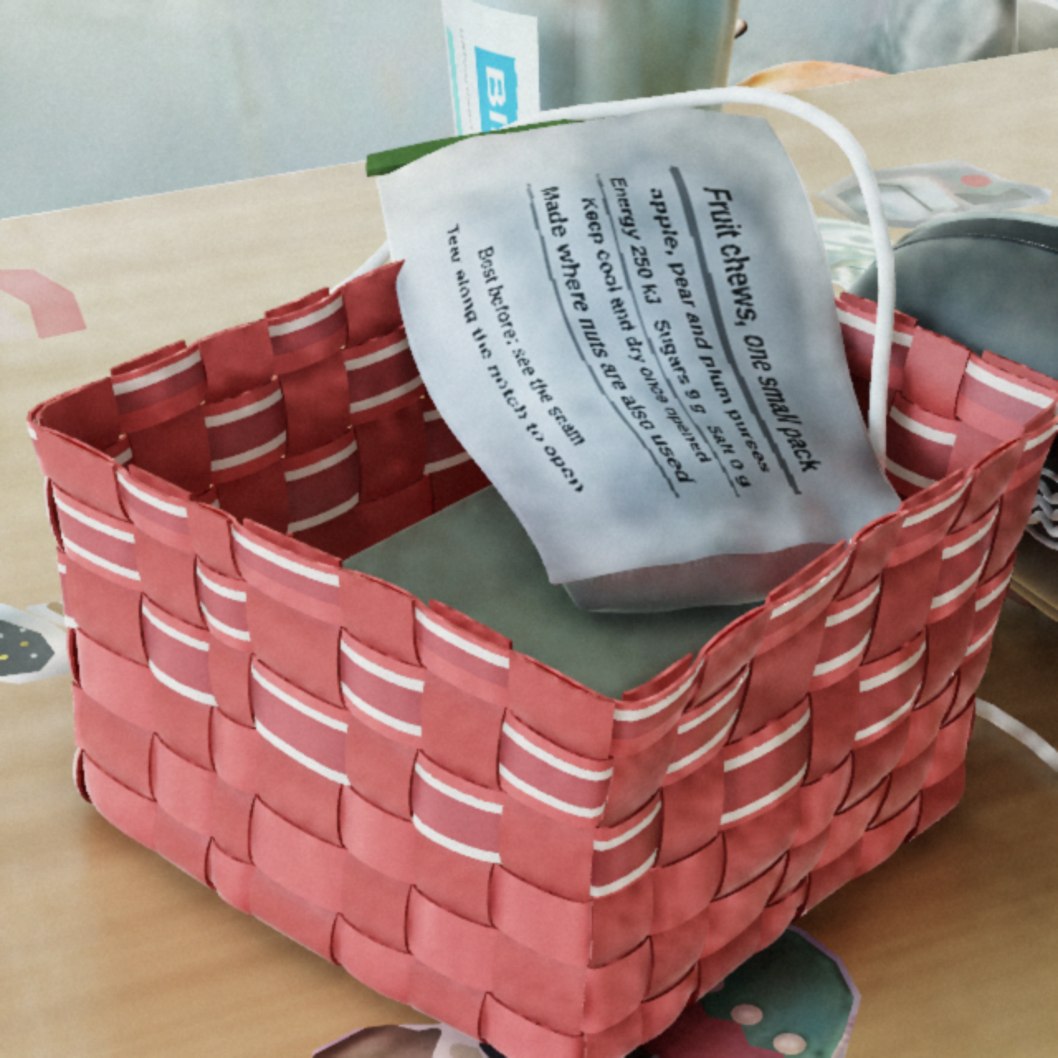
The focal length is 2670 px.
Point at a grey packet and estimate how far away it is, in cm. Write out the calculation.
Pixel: (576, 283)
Opposite edges: (445, 420), (834, 303)
Span in pixels = √((834 - 445)² + (420 - 303)²) = 406 px
True span ≈ 7.6 cm
Distance = focal length × true span / span in pixels = 2670 × 7.6 / 406 = 50.0 cm
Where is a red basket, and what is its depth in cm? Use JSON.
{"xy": [548, 888], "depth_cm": 41.7}
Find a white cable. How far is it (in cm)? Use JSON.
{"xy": [880, 369], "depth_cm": 48.4}
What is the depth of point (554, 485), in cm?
46.7
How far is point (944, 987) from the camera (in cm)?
46.0
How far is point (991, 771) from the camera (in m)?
0.52
